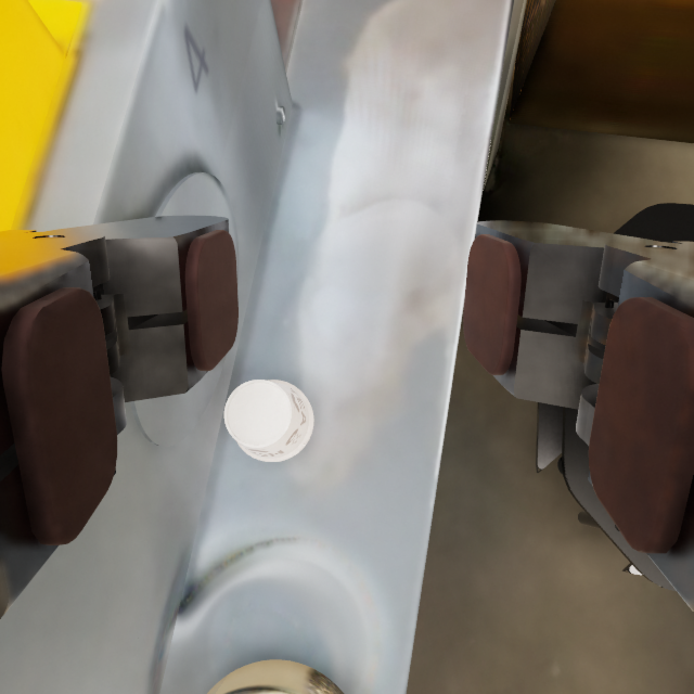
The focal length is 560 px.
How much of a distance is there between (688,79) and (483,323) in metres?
1.074

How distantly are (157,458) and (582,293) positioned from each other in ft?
0.649

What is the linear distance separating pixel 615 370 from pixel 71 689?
0.220 metres

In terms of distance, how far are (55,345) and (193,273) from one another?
0.052m

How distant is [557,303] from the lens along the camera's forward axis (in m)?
0.110

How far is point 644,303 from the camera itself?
6.9cm

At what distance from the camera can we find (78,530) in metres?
0.070

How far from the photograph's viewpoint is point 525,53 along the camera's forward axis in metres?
1.043

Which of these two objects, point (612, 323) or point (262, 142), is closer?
point (612, 323)

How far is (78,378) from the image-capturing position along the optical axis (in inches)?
2.75

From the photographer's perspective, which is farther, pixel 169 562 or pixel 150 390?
pixel 169 562

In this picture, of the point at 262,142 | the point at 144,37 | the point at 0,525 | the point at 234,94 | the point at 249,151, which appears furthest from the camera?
the point at 262,142

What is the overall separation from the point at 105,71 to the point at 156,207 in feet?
0.152

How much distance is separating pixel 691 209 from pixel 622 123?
370 mm

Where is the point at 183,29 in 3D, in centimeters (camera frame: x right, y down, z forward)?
(-5.9, -11.5, 20.3)

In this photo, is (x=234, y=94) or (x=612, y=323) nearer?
(x=612, y=323)

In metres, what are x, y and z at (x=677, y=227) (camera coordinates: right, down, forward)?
(0.464, -0.169, 0.785)

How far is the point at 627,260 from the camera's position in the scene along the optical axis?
0.293 ft

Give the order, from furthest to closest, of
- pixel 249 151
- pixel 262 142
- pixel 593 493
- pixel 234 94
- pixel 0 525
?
pixel 593 493 > pixel 262 142 > pixel 249 151 > pixel 234 94 > pixel 0 525

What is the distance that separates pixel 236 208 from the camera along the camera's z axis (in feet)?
0.977

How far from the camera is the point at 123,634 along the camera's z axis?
24.0cm

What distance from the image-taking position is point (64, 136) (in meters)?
0.172

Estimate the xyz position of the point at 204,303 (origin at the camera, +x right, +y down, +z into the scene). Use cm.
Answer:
(-3.0, -0.9, 11.9)
